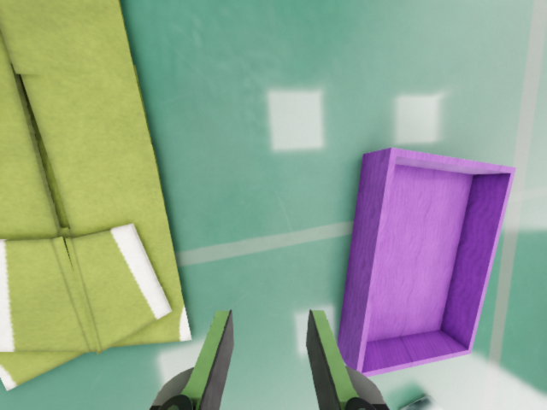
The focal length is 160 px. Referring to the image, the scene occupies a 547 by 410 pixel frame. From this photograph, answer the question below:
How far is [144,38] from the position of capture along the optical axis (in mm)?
144

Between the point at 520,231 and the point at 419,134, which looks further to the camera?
the point at 520,231

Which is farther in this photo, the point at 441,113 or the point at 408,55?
the point at 441,113

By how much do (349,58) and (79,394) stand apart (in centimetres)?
46.5

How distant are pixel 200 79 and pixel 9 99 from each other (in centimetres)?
14.0

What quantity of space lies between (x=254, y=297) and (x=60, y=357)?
0.185 m

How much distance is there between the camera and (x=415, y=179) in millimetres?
224

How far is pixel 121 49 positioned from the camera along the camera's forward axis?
0.135 m

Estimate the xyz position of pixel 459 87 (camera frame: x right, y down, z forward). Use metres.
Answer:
(0.257, -0.163, 0.226)

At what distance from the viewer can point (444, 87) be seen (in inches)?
8.69

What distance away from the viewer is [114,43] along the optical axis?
13.3 cm

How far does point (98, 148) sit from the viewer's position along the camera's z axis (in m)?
0.139

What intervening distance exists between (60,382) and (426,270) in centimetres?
46.6

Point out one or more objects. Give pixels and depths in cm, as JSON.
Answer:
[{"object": "box", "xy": [402, 313], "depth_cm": 25.2}]

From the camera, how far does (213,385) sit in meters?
0.064

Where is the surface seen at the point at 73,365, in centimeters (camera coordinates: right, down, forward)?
(-20.2, 16.2, 16.5)

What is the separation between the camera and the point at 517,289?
1.049 feet
